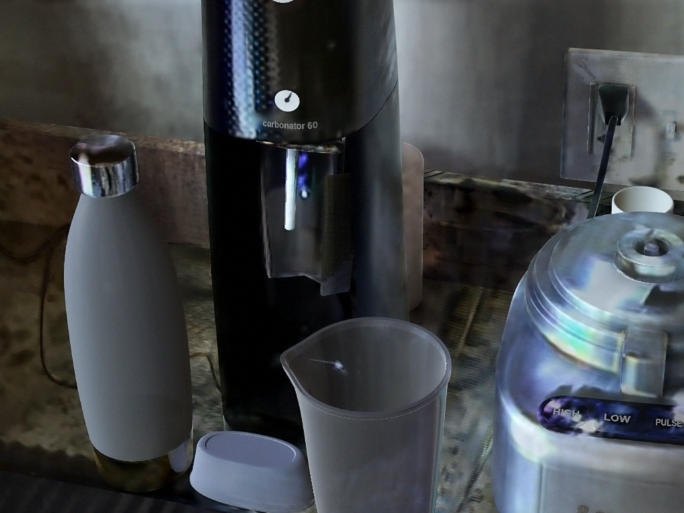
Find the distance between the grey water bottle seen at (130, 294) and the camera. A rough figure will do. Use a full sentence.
Relative to the camera, the grey water bottle seen at (130, 294) sits at a depth of 1.05 metres.
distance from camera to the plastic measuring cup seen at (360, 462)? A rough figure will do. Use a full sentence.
The plastic measuring cup seen at (360, 462) lies at roughly 0.97 metres from the camera.
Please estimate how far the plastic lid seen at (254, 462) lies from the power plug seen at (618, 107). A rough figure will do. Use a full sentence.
The estimated distance from the power plug seen at (618, 107) to the plastic lid seen at (254, 462) is 0.40 metres.
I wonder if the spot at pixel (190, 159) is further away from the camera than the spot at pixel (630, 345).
Yep
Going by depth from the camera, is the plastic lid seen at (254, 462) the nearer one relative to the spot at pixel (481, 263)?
Yep
